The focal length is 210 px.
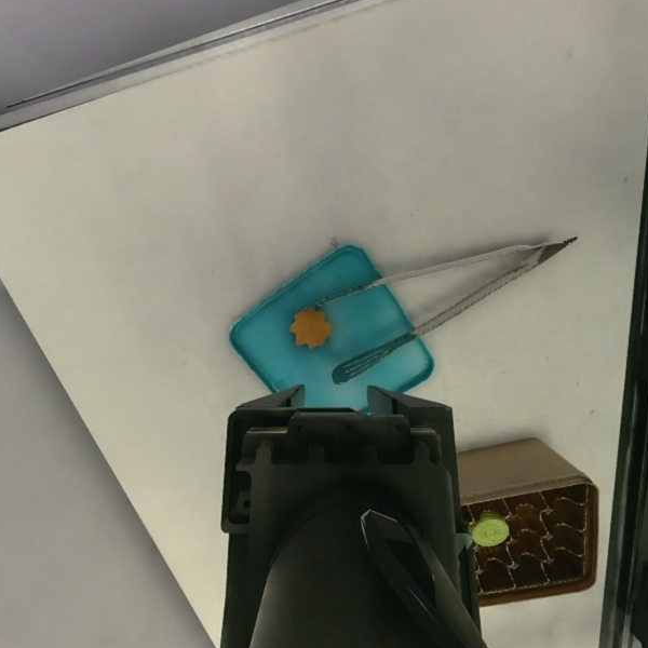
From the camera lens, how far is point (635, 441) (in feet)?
0.981

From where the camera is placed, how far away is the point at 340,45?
0.187 m

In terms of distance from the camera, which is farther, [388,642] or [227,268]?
[227,268]

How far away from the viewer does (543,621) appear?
15.10 inches

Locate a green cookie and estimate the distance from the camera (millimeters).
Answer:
[490, 535], 262 millimeters

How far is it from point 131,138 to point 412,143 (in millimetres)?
278

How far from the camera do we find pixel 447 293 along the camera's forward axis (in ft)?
0.791

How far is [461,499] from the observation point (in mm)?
242

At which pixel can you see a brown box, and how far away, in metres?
(502, 470), 0.258 metres

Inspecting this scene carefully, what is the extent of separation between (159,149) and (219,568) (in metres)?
0.603

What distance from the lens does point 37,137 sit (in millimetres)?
206

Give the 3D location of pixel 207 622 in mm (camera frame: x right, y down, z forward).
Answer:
(-214, 546, 395)

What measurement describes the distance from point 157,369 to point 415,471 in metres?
0.311

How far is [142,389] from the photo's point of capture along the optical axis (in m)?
0.276

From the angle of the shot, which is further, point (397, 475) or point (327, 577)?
point (397, 475)

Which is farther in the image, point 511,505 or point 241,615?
point 511,505

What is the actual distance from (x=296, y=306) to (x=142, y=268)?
0.590ft

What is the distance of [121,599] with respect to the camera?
299mm

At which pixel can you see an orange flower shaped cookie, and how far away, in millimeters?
[306,331], 233 millimeters

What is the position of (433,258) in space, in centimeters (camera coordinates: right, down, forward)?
(12.0, -7.3, 23.2)
